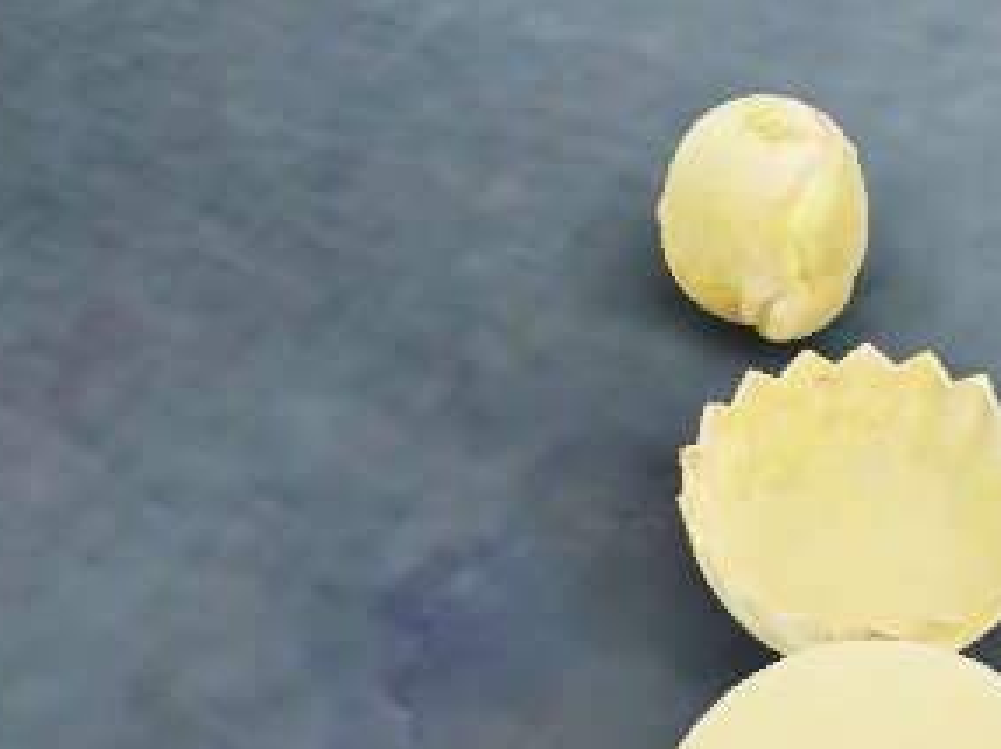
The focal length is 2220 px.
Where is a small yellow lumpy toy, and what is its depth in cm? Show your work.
Pixel: (782, 250)
Edges: (731, 321), (802, 105)
Size in pixels = √((802 − 731)² + (321 − 105)²) = 227 px
True size ≈ 3.3 cm
Distance = focal length × true size / size in pixels = 2220 × 3.3 / 227 = 32.3 cm
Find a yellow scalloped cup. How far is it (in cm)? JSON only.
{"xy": [771, 516], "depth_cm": 29.8}
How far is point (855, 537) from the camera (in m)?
0.30
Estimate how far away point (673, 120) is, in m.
0.36
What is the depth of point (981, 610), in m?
0.27
